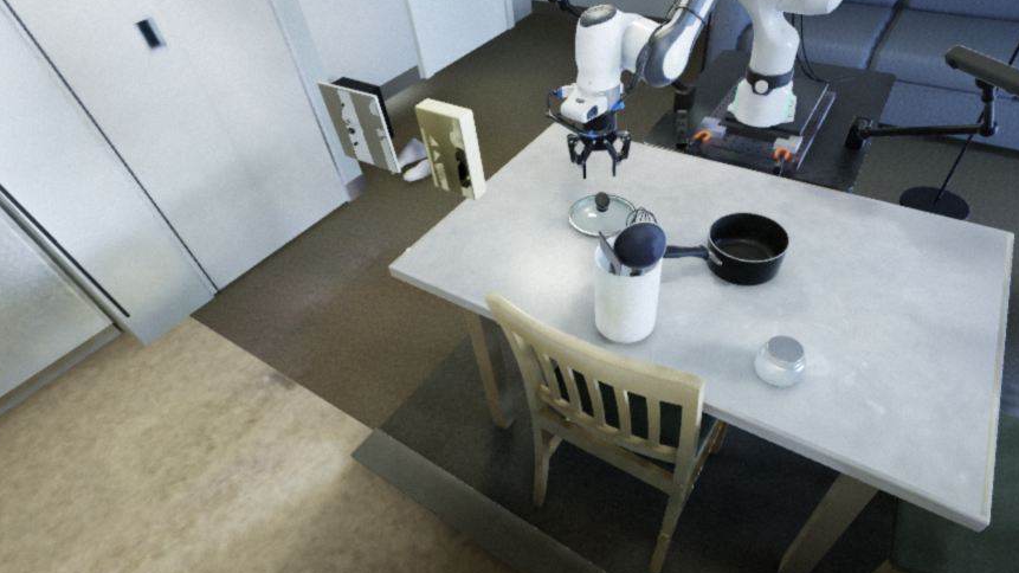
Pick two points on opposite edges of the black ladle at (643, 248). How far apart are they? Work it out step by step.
Physical size ≈ 7.4 cm
Opposite edges: (627, 226), (655, 264)
Size in the image = sqrt((655 - 627)^2 + (264 - 226)^2) = 47 px
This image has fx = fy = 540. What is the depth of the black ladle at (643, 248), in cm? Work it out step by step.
Distance from the camera = focal length * physical size / size in the image = 540 * 7.4 / 47 = 85.0 cm
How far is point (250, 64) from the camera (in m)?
2.157
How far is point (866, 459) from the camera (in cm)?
86.9
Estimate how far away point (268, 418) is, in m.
1.923
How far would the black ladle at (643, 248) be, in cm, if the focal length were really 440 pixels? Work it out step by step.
Distance from the camera = focal length * physical size / size in the image = 440 * 7.4 / 47 = 69.3 cm
